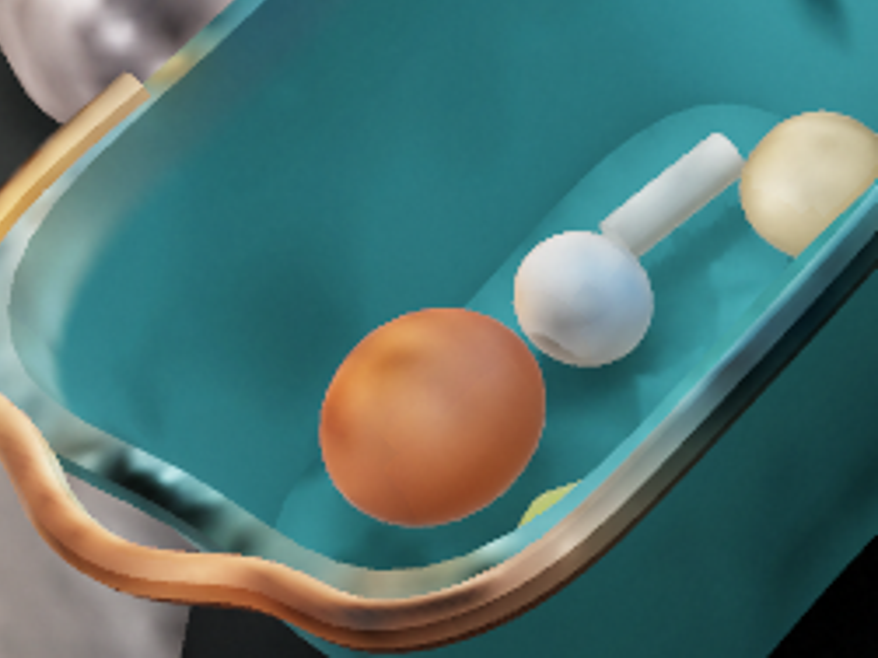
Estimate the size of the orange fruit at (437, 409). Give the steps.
Actual size ≈ 5.5 cm
Edges: (348, 500), (515, 332)
Apparent size = √((515 - 348)² + (500 - 332)²) = 237 px
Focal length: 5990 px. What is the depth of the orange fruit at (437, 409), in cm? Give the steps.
Depth = focal length · actual size / apparent size = 5990 · 5.5 / 237 = 139.0 cm
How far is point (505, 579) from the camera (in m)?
1.234
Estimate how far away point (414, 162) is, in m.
1.432
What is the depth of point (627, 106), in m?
1.464
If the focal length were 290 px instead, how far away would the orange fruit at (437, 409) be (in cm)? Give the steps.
Depth = focal length · actual size / apparent size = 290 · 5.5 / 237 = 6.7 cm
